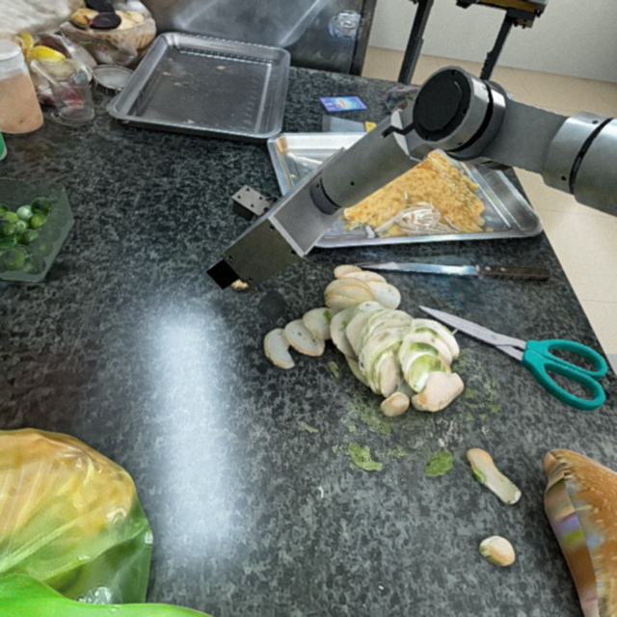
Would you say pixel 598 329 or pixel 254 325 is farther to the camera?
pixel 598 329

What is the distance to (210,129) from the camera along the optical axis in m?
0.734

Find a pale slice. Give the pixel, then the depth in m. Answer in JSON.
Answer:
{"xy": [432, 338], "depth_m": 0.512}

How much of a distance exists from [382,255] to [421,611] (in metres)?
0.414

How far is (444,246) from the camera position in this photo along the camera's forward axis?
66.2 centimetres

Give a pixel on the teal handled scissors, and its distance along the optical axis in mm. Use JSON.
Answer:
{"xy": [531, 362], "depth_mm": 523}

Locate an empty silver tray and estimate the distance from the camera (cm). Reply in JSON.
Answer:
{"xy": [254, 75], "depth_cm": 94.3}

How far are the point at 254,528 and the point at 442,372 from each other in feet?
0.796

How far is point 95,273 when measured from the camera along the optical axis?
21.39 inches

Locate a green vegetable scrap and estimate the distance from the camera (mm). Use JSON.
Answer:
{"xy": [439, 469], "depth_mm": 437}

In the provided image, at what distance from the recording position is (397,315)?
0.532 m

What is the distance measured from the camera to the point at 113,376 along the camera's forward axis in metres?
0.458

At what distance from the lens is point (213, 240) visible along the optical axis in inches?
23.89

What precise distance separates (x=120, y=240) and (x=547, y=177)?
1.617ft

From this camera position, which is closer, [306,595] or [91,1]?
[306,595]

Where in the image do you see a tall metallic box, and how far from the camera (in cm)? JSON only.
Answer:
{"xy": [361, 45], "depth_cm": 99.2}

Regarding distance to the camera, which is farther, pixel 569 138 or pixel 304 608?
pixel 304 608

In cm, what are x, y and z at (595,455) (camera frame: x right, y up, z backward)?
(29.7, -15.2, -47.1)

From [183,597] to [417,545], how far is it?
195 millimetres

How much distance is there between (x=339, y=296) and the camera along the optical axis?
55.1 cm

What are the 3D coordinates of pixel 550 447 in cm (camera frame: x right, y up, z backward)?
(25.1, -14.4, -47.0)

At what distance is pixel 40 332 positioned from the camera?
481 mm
